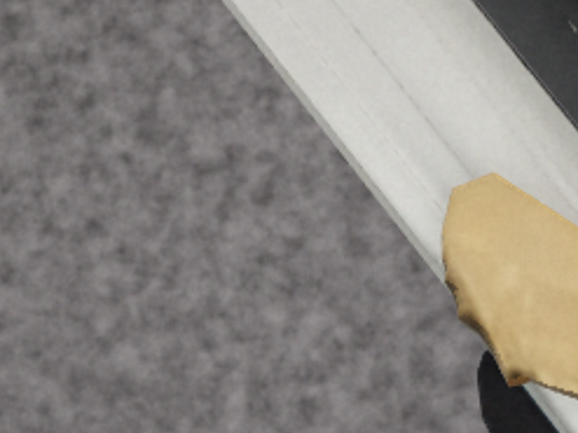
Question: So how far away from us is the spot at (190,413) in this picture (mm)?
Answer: approximately 1116 mm

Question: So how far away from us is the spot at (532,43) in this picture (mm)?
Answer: approximately 492 mm

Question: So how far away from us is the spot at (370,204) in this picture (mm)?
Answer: approximately 1123 mm

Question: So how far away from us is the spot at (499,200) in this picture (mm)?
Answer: approximately 486 mm

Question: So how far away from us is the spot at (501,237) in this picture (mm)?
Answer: approximately 485 mm

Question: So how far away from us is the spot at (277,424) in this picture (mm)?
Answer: approximately 1112 mm

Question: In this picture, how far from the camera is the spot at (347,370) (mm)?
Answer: approximately 1113 mm

